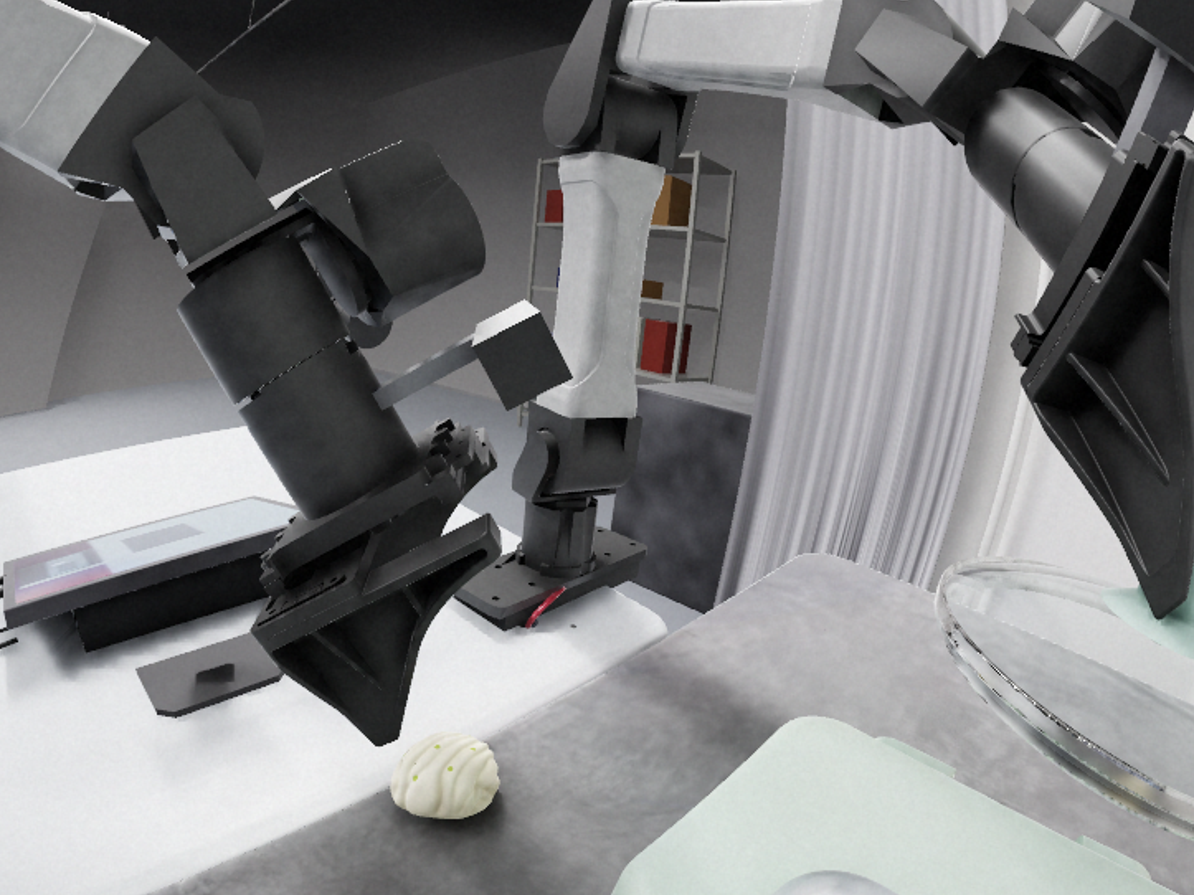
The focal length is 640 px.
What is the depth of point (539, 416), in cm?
49.4
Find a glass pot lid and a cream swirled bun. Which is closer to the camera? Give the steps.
Glass pot lid: at (1062, 662), depth ≈ 11.4 cm
Cream swirled bun: at (459, 763), depth ≈ 31.4 cm
Comparison: 11.4 < 31.4
Answer: glass pot lid
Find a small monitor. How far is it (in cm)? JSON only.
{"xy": [124, 568], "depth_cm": 40.7}
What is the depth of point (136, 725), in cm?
34.3
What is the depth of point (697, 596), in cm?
213.3
